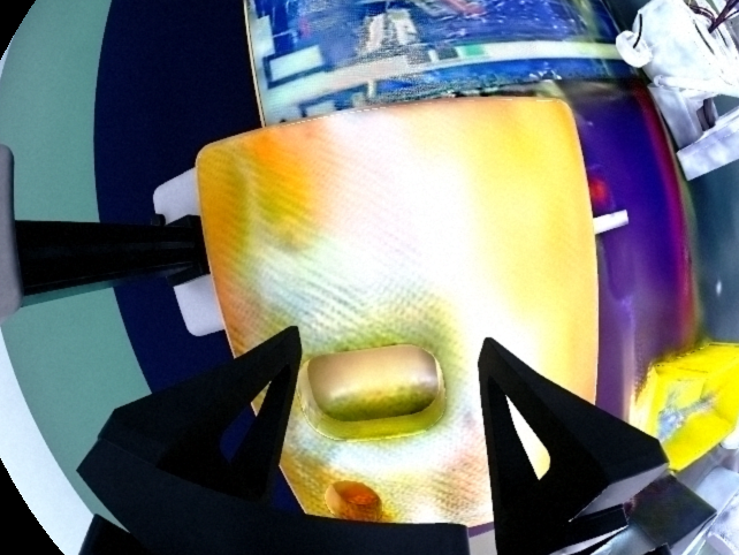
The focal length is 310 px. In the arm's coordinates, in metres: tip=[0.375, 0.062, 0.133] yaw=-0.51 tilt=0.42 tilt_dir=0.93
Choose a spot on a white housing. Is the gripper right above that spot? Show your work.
White housing: at (670, 60)
Spot straight below the gripper: (387, 318)
Gap right in the picture ≈ 0.242 m
Gap up in the picture ≈ 0.229 m
Picture right, in the arm's axes = (cos(yaw), sin(yaw)) = (cos(-0.51), sin(-0.51)) = (0.873, -0.488)
Picture up, in the arm's axes = (-sin(yaw), cos(yaw)) = (0.488, 0.873)
Move = gap right × picture right + gap up × picture up = 0.242 × (0.873, -0.488) + 0.229 × (0.488, 0.873) = (0.323, 0.082) m
Target = tip + move = (0.375, 0.062) + (0.323, 0.082) = (0.698, 0.144) m
Length of the move = √(0.323² + 0.082²) = 0.333 m
Lined up (within 0.02 m)? 0.333 ≥ 0.02, so no
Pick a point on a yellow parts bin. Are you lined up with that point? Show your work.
Yellow parts bin: at (695, 425)
Spot straight below the gripper: (387, 318)
Gap right in the picture ≈ 0.378 m
Gap up in the picture ≈ -0.153 m
Picture right, in the arm's axes = (cos(yaw), sin(yaw)) = (cos(-0.51), sin(-0.51)) = (0.873, -0.488)
Picture up, in the arm's axes = (-sin(yaw), cos(yaw)) = (0.488, 0.873)
Move = gap right × picture right + gap up × picture up = 0.378 × (0.873, -0.488) + (-0.153) × (0.488, 0.873) = (0.255, -0.318) m
Target = tip + move = (0.375, 0.062) + (0.255, -0.318) = (0.630, -0.256) m
Length of the move = √(0.255² + (-0.318)²) = 0.408 m
Lined up (within 0.02 m)? 0.408 ≥ 0.02, so no
